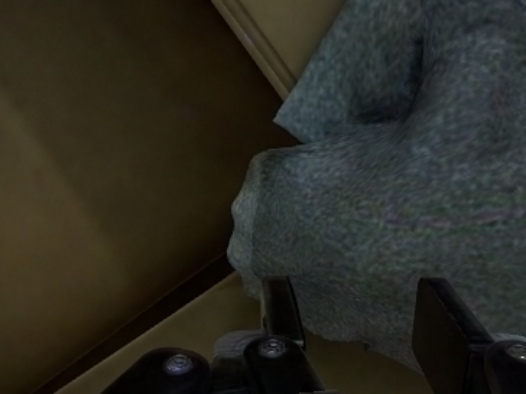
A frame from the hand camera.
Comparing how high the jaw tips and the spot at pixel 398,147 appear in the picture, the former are lower.
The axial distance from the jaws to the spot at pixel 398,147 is 0.117 m.
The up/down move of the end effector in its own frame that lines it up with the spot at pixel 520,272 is 0.026 m down.
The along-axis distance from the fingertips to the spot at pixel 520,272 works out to 0.090 m.
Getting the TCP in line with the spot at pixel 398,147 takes 0.040 m right and 0.020 m up.
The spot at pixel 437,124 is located 0.126 m from the end effector's fingertips.
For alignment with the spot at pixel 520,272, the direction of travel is right.
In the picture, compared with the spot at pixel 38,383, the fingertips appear higher.
